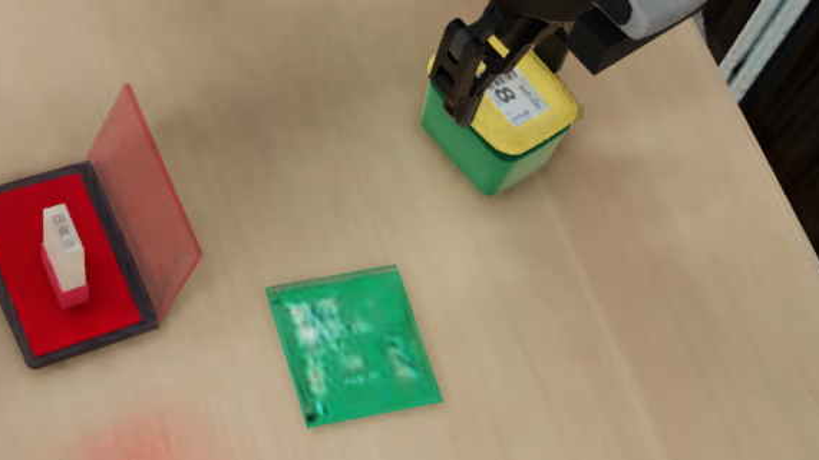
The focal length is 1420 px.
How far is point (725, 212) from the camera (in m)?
1.019
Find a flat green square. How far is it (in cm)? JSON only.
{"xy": [363, 326], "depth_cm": 91.0}
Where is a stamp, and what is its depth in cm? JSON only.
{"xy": [62, 268], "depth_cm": 83.3}
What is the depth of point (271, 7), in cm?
102.7
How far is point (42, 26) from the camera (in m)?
0.980
